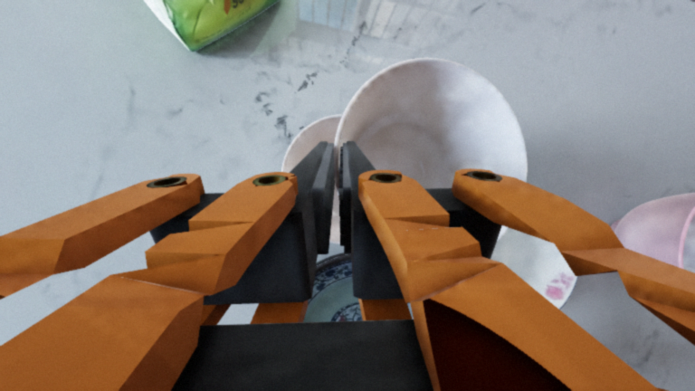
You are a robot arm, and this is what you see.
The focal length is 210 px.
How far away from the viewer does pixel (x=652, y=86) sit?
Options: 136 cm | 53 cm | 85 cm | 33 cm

33 cm

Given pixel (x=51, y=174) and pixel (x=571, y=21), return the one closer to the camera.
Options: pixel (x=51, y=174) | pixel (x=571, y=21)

pixel (x=51, y=174)

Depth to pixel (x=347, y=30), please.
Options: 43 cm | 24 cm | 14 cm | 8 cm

24 cm

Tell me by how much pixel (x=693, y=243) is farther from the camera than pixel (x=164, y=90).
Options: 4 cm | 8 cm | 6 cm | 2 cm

8 cm

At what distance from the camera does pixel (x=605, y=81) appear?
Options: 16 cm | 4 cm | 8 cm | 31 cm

31 cm

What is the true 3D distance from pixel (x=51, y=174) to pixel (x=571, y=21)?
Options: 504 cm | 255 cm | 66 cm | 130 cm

66 cm

